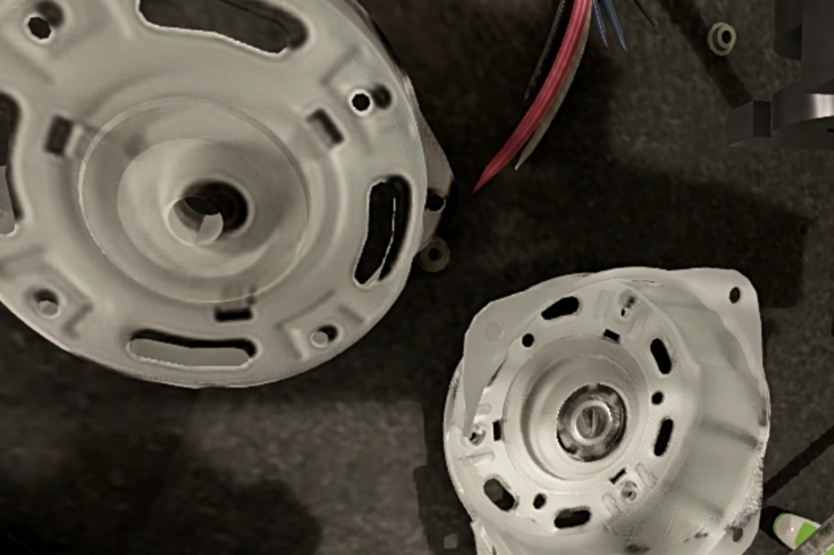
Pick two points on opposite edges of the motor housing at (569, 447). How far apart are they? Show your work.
Physical size: about 8.4 cm
Opposite edges: (447, 464), (769, 420)
Size in pixels = sqrt((769 - 447)^2 + (464 - 420)^2) = 325 px
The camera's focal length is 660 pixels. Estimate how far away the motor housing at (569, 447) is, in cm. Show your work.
Distance = focal length * physical size / size in pixels = 660 * 8.4 / 325 = 17.1 cm
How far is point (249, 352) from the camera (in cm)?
12.5
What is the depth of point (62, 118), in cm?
9.9
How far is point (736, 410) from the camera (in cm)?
17.8
